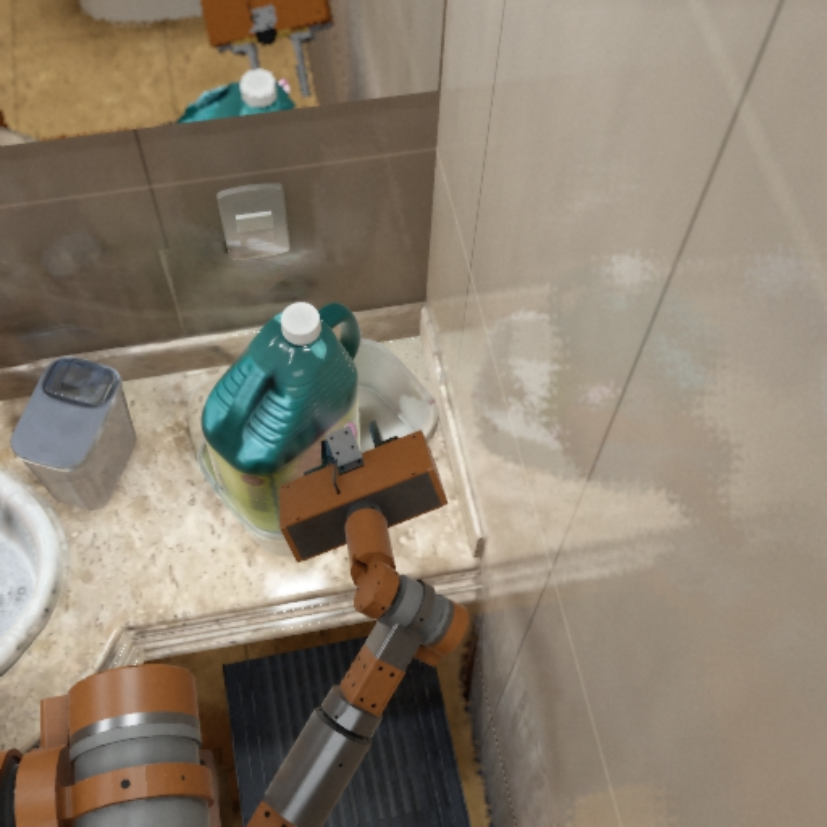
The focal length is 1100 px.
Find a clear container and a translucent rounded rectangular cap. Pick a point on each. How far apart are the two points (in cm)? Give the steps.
Clear container: at (89, 480), depth ≈ 130.1 cm
Translucent rounded rectangular cap: at (91, 383), depth ≈ 127.7 cm
Offset in the image plane ≈ 11.4 cm
Depth offset = 130.1 − 127.7 = 2.4 cm
Distance = √(offset in the image plane² + depth offset²) = √(11.4² + 2.4²) = 11.6 cm
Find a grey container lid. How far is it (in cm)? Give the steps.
Pixel: (49, 427)
Opposite edges: (30, 396), (103, 430)
Span in the image = √((103 − 30)² + (430 − 396)²) = 81 px
Actual span ≈ 9.9 cm
Depth = focal length × actual span ÷ span in the image = 1100 × 9.9 ÷ 81 = 134.4 cm
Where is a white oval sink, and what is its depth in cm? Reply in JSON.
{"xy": [20, 516], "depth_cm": 136.2}
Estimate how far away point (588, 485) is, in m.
0.810
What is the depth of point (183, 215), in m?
1.219
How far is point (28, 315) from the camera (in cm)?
132.3
